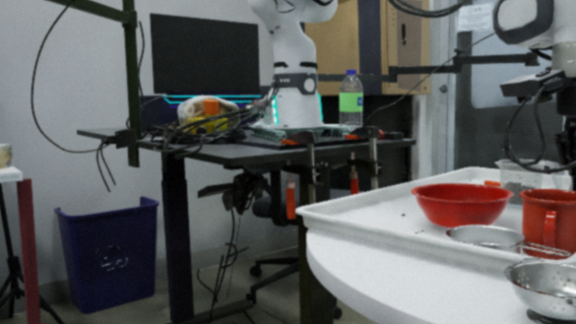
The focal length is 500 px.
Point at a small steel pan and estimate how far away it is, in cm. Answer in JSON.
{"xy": [510, 239], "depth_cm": 68.6}
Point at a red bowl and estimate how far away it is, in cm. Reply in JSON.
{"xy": [474, 204], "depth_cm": 75.0}
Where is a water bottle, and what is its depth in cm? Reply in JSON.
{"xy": [353, 115], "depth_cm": 142.0}
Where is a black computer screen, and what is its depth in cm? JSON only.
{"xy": [233, 67], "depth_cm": 171.1}
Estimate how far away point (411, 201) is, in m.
1.022
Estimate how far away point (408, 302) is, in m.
0.530
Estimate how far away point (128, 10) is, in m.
1.320
